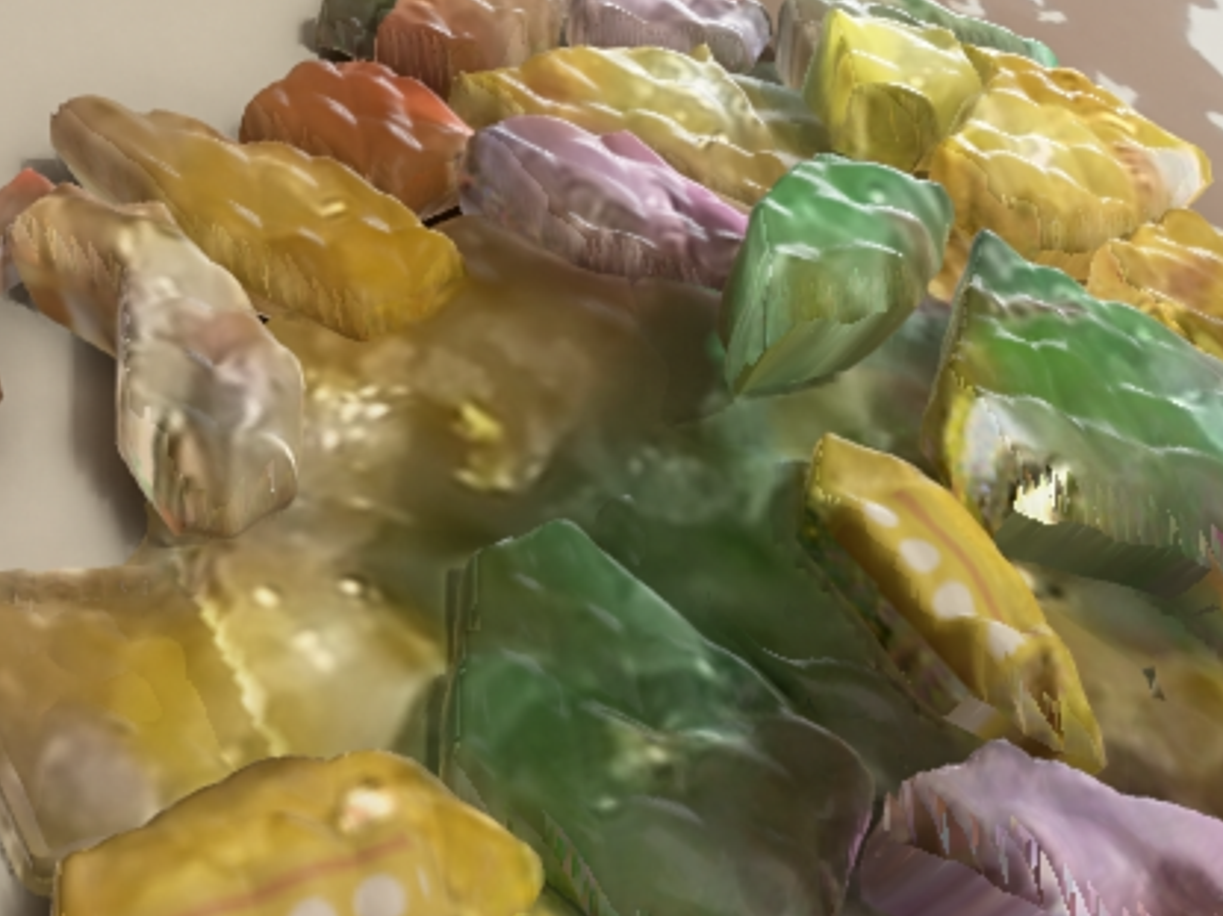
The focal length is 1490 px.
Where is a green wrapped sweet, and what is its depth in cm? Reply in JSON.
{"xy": [853, 242], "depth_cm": 12.7}
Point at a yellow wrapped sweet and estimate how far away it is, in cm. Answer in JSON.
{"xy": [534, 402], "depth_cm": 13.2}
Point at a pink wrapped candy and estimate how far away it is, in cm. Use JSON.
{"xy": [520, 157], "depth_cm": 14.6}
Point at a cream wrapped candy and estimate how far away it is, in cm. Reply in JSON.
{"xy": [184, 307], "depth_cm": 12.3}
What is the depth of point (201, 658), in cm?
11.0
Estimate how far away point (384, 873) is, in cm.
9.5
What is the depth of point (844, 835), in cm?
10.7
